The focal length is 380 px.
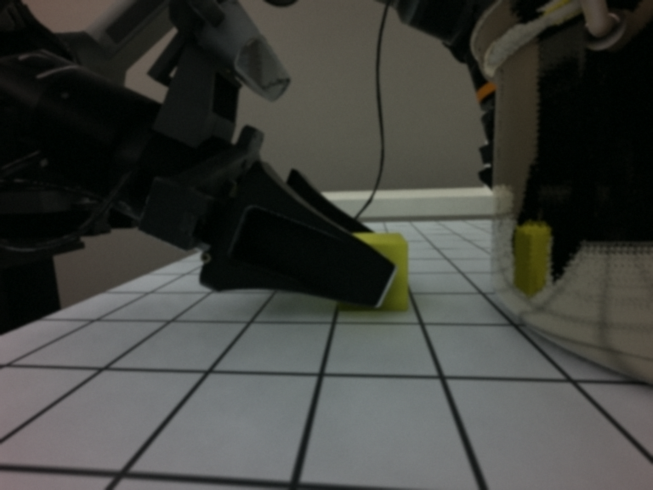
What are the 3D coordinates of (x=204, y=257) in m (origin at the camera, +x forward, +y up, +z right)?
(0.145, -0.005, -0.047)

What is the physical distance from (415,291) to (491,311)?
4.6 centimetres

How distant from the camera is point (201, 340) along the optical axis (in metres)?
0.155

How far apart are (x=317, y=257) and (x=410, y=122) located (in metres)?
1.150

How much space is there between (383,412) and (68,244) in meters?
0.542

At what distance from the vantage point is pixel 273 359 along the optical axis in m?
0.136

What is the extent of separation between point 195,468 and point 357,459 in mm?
37

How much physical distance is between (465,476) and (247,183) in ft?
0.358

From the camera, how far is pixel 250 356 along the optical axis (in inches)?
5.50

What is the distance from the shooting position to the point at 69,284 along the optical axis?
1440 mm

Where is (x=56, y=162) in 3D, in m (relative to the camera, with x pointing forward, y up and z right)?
(0.176, 0.038, -0.127)

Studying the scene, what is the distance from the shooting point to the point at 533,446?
88mm

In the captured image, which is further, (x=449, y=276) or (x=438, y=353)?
(x=449, y=276)

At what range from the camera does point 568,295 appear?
0.121 meters

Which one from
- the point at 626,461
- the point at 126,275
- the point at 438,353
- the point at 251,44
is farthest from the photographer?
the point at 126,275

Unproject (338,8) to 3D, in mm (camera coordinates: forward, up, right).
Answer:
(1170, 736, 38)

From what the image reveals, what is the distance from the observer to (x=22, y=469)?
0.086 m

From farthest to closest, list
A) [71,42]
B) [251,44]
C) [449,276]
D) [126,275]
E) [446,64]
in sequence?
[126,275] > [446,64] > [71,42] > [449,276] > [251,44]

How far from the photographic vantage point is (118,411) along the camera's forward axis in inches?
4.22

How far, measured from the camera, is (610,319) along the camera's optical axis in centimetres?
11.0

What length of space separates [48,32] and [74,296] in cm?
152.6

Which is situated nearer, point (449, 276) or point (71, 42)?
point (449, 276)

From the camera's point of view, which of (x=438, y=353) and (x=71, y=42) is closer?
(x=438, y=353)
